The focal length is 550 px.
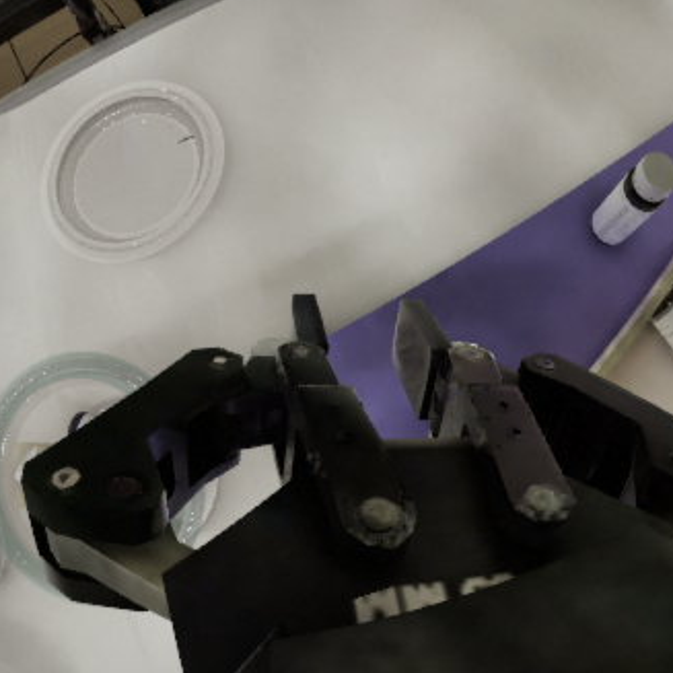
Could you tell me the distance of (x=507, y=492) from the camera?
0.265 ft

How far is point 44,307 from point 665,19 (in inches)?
19.81

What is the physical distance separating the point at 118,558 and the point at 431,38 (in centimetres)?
36.6

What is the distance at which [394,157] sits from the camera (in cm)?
32.3

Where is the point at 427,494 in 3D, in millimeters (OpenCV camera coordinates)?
(15, 26, 88)

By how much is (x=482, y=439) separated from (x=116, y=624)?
29.3cm

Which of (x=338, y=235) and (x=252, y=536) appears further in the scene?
(x=338, y=235)

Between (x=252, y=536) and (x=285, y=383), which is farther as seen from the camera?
(x=285, y=383)

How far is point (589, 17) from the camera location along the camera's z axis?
329 millimetres

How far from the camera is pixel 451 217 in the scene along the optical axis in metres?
0.314

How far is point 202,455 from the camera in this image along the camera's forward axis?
122 mm

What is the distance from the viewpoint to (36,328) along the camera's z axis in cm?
32.3

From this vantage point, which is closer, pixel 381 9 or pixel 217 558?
pixel 217 558

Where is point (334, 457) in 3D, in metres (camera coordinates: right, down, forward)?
(0.000, 0.019, 0.086)

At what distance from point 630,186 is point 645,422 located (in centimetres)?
18.4

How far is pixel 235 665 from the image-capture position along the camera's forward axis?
0.201 ft

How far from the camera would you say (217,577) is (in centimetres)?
7.0
